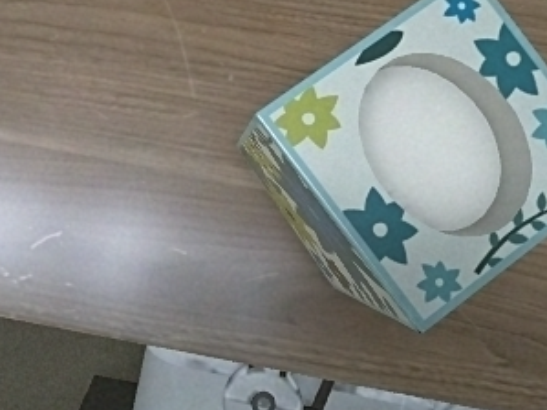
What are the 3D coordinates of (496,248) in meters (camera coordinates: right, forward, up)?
(0.088, 0.264, -0.016)

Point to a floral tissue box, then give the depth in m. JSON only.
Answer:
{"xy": [397, 129], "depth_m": 0.282}

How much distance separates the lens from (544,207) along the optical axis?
0.27 m

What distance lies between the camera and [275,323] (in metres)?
0.38

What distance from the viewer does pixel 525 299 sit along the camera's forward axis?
1.332 feet

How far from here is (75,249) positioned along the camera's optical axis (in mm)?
356

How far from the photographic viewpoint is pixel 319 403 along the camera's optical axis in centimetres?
86.3

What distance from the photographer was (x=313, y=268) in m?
0.38

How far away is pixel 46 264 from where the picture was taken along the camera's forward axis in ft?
1.16

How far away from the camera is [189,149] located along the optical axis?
37.1 cm

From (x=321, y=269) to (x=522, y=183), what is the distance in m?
0.14

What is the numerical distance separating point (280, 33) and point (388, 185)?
0.495ft

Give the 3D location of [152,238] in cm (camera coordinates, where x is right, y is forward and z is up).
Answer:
(-7.5, 36.5, -2.0)
